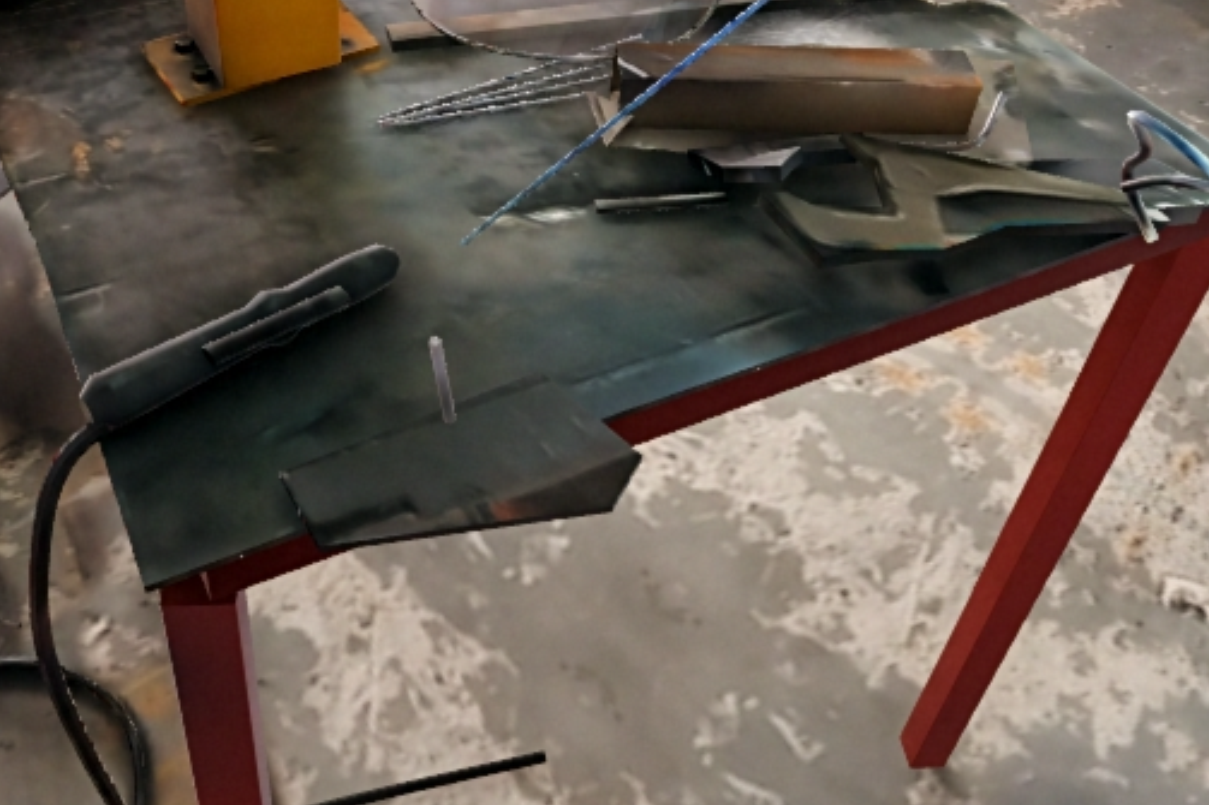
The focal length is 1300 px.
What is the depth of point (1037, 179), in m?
0.932
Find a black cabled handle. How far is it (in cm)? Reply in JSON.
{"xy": [292, 313], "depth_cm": 80.8}
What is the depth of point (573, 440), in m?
0.768
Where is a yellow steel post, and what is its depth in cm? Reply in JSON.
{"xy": [296, 15], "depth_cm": 101.8}
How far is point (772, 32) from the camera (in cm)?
113.1
